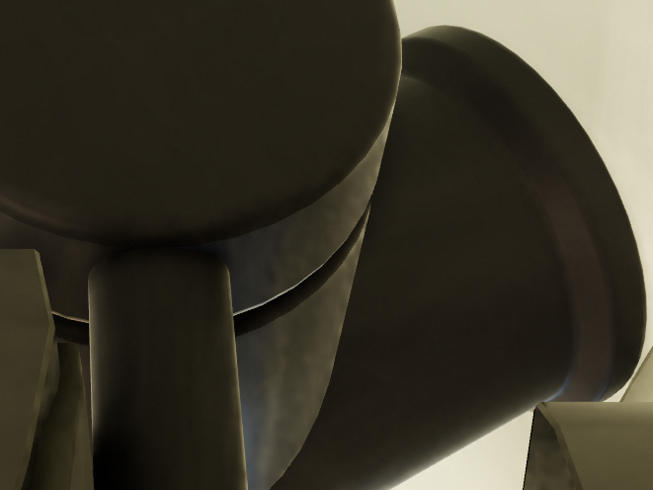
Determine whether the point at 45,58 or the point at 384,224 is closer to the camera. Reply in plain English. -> the point at 45,58
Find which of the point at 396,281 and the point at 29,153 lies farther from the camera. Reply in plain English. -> Probably the point at 396,281.
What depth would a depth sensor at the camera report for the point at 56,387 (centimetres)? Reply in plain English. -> About 6.5cm from the camera.
